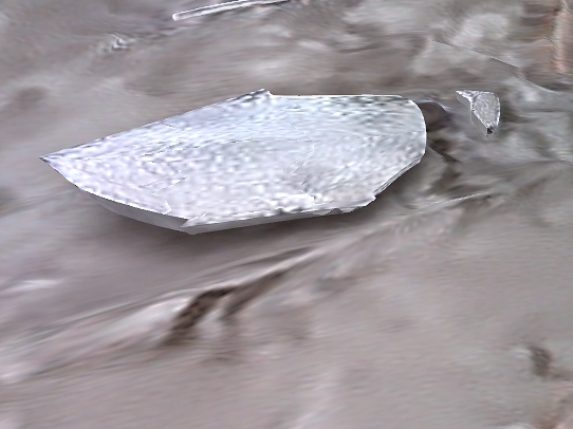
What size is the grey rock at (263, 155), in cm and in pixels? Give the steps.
True size: about 18.2 cm
Opposite edges: (72, 183), (425, 133)
Size in pixels = sqrt((425 - 72)^2 + (183 - 133)^2) = 357 px
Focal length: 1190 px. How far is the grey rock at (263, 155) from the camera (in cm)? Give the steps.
Depth = focal length * true size / size in pixels = 1190 * 18.2 / 357 = 60.7 cm
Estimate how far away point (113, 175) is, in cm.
60.2
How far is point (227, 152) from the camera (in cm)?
60.1
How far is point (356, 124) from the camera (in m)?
0.614
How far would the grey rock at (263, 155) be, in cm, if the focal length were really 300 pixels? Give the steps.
Depth = focal length * true size / size in pixels = 300 * 18.2 / 357 = 15.3 cm
